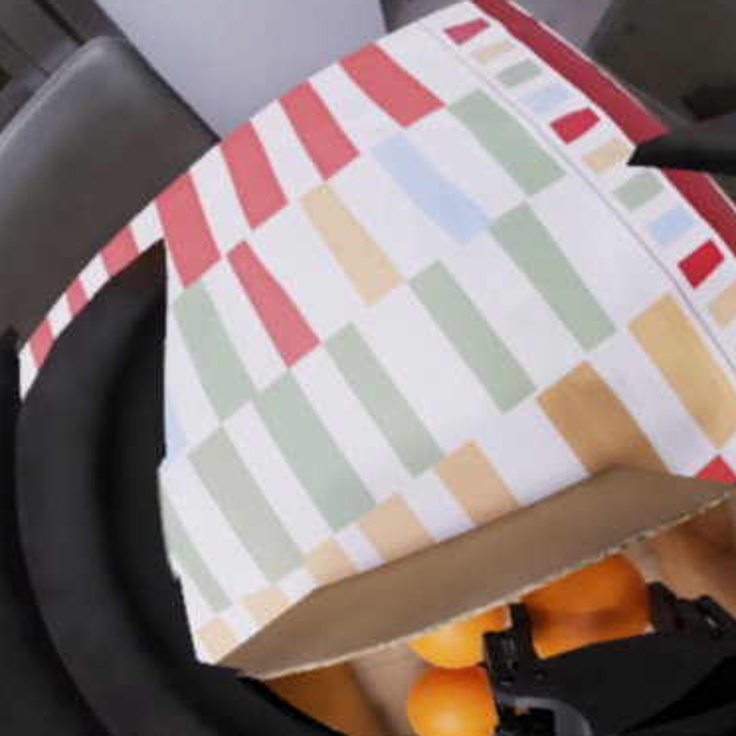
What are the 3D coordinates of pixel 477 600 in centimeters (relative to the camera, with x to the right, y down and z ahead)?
(3.3, 7.6, 13.2)

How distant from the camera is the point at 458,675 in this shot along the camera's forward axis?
0.719ft

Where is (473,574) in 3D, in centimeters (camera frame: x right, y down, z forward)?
(4.0, 8.3, 16.5)

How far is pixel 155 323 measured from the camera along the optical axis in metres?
0.017

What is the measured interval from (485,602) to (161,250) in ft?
0.466

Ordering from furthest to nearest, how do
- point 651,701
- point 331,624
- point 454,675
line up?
point 454,675 > point 331,624 > point 651,701

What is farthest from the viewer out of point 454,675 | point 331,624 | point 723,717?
point 454,675

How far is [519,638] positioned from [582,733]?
0.193 feet

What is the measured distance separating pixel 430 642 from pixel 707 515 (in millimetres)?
153

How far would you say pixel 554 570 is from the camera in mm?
123

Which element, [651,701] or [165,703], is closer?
[165,703]

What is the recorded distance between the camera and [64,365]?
1.5 cm

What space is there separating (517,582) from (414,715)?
15.9 centimetres

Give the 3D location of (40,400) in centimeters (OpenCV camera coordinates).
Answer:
(-1.2, 0.1, 1.4)

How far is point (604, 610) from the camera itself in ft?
0.467

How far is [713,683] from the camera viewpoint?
0.031ft

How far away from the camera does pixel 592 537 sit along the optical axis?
5.40 inches

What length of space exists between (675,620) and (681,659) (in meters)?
0.047

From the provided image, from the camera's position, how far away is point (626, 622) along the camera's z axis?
0.140m

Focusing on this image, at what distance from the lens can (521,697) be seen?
0.315ft

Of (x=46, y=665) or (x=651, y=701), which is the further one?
(x=651, y=701)

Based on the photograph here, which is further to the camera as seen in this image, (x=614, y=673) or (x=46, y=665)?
(x=614, y=673)
